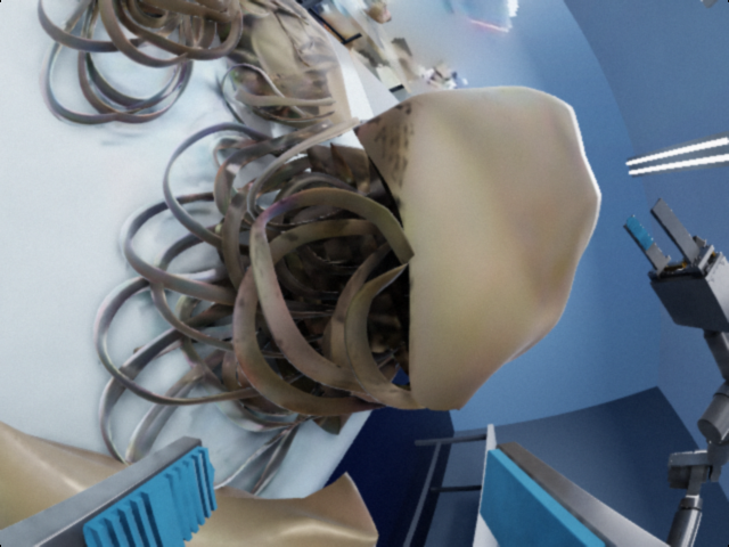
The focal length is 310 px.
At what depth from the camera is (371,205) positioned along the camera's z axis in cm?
24.7

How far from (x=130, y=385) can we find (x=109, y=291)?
8.9 cm

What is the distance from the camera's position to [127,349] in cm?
22.2

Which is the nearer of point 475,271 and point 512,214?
point 475,271

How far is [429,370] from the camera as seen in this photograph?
213 mm

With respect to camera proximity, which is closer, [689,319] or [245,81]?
[689,319]

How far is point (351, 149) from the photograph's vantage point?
0.388m

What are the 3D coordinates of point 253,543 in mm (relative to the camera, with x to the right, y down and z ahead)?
(-80, 193, 156)

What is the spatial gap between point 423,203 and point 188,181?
0.926 ft

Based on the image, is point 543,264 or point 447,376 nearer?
point 447,376

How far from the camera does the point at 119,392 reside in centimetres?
19.1

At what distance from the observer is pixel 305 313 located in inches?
12.46

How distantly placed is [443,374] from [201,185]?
34.9 cm

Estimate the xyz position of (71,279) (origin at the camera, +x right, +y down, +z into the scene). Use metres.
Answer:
(-0.251, 0.005, 0.184)

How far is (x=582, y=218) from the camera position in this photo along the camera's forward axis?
29.3 centimetres

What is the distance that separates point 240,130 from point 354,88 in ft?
2.966

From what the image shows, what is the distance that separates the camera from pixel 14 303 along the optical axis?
0.131 m

